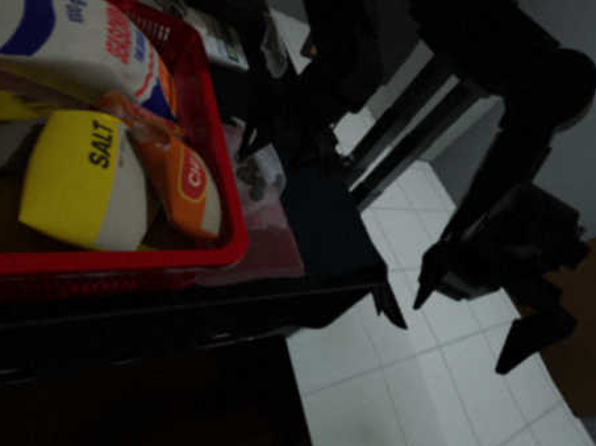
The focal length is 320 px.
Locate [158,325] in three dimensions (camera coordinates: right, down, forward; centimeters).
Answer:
(-18.0, 13.2, 41.4)

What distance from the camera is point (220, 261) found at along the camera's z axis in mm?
293

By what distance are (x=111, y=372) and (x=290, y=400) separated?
23.9 centimetres

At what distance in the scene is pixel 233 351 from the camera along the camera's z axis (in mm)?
464

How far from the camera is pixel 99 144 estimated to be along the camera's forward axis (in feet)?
0.957

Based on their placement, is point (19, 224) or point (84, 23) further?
point (84, 23)

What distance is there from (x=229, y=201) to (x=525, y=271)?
0.315 metres

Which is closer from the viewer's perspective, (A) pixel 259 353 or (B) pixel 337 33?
(B) pixel 337 33

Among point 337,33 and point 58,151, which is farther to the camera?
point 337,33

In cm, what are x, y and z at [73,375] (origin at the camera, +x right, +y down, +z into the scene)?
(-25.5, 17.3, 36.5)

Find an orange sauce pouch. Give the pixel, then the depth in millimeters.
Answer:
[194, 204], 312 millimeters

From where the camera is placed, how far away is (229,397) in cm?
42.8

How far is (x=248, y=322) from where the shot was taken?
53.0 cm

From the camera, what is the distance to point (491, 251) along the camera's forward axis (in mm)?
345

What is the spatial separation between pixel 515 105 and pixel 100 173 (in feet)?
2.018

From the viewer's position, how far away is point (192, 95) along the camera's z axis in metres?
0.450

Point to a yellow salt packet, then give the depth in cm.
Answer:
[76,199], 26.2 cm

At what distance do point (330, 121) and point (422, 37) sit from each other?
17.96 inches

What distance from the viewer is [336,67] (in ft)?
1.194
